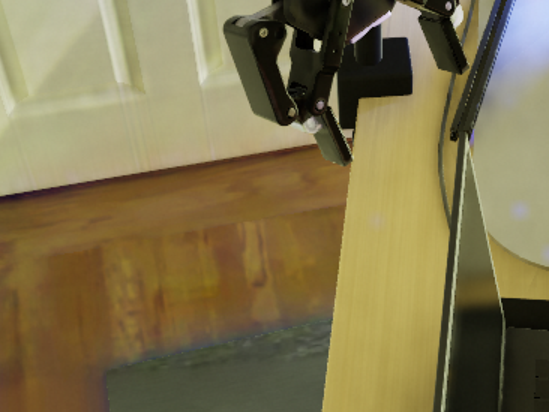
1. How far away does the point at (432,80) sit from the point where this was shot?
1.36 metres.
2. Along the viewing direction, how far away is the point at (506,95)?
1.33 metres.
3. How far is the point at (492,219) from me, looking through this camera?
1.23 metres.
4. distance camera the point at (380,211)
1.25 metres.
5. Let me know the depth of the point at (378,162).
1.29 metres.
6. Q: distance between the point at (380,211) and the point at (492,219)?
0.11 metres.
